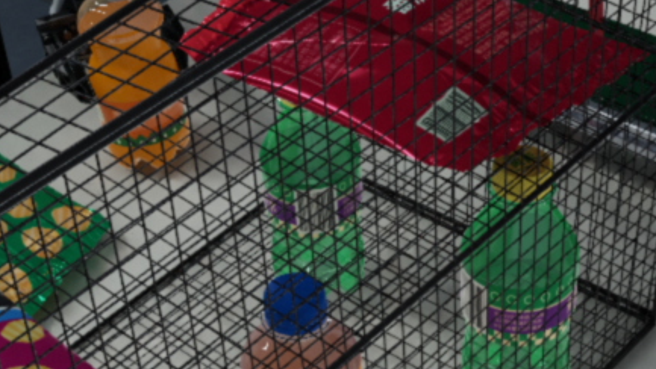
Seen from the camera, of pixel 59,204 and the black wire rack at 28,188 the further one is pixel 59,204.
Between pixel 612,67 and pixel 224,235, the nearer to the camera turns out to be pixel 612,67.
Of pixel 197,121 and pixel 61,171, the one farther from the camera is pixel 197,121.
